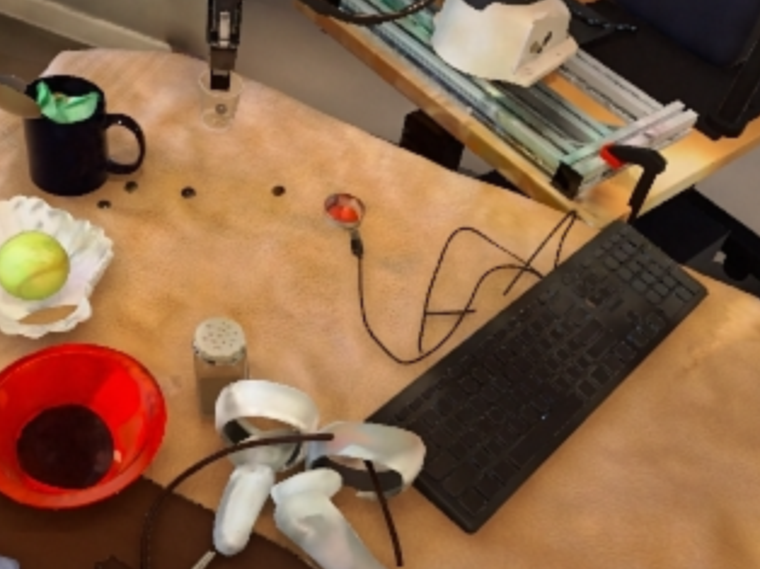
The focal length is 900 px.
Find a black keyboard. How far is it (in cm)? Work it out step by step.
Position in the image: (519, 391)
Endpoints: (491, 318), (589, 416)
Apparent size = sqrt((589 - 491)**2 + (416 - 318)**2) = 139 px
True size ~ 13.3 cm
Distance from the camera = focal length * true size / apparent size = 900 * 13.3 / 139 = 86.1 cm
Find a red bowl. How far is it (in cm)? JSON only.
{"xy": [61, 451], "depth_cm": 72.9}
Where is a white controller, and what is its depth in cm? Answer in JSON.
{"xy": [315, 529], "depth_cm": 68.5}
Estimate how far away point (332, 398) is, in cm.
81.8
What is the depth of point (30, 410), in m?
0.740
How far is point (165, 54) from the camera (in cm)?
113.7
